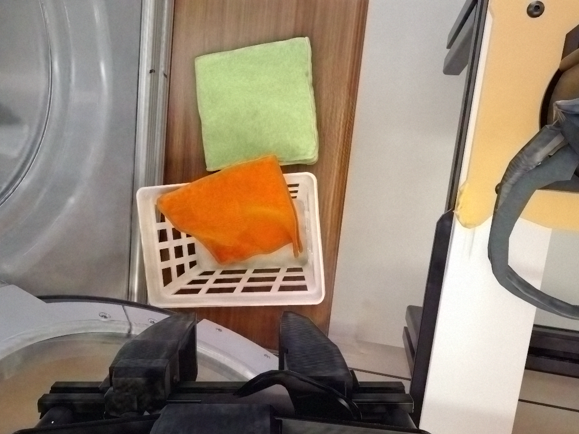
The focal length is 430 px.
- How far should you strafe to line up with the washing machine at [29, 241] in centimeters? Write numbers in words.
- left: fourteen centimetres
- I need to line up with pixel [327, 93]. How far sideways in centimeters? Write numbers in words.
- right: six centimetres
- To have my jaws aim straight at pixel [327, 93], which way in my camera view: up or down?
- up
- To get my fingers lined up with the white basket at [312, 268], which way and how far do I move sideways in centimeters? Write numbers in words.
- right: five centimetres
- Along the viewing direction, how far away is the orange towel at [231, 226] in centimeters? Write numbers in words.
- thirty-six centimetres
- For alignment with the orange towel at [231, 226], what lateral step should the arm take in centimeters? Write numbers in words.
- left: two centimetres
